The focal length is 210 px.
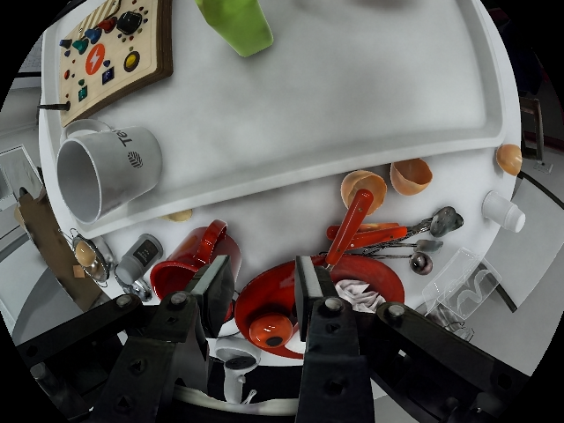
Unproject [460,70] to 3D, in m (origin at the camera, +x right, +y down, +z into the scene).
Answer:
(0.211, -0.167, 0.135)

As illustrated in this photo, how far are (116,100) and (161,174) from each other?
0.12 meters

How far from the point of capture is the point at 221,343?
0.32 metres

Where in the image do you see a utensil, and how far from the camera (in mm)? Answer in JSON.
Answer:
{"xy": [361, 229], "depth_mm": 217}

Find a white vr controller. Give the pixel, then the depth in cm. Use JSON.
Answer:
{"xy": [232, 370], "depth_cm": 29.8}

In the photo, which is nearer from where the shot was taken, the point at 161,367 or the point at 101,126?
the point at 161,367

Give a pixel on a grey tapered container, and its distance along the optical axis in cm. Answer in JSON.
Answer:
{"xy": [129, 268], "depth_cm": 19.2}

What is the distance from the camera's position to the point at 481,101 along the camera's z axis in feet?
0.48

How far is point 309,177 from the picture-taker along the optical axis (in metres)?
0.18

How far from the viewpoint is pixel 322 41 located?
0.15m

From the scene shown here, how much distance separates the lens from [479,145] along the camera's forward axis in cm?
14.6

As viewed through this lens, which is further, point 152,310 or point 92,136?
point 92,136

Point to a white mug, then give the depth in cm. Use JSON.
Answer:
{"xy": [107, 169], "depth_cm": 11.9}

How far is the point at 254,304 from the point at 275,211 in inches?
5.46

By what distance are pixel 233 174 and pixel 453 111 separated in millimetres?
261

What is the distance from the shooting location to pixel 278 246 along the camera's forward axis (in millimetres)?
243

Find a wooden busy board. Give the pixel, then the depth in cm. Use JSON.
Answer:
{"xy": [143, 58], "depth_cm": 12.7}

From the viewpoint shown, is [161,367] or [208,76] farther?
[208,76]

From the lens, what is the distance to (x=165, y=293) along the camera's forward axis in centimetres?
19.2

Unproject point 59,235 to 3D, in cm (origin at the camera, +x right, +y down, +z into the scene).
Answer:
(-80.3, 8.7, 42.5)

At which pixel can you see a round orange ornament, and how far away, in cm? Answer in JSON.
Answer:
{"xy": [270, 334], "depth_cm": 24.5}

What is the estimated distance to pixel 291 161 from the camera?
188 millimetres

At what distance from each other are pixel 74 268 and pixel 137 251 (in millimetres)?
588
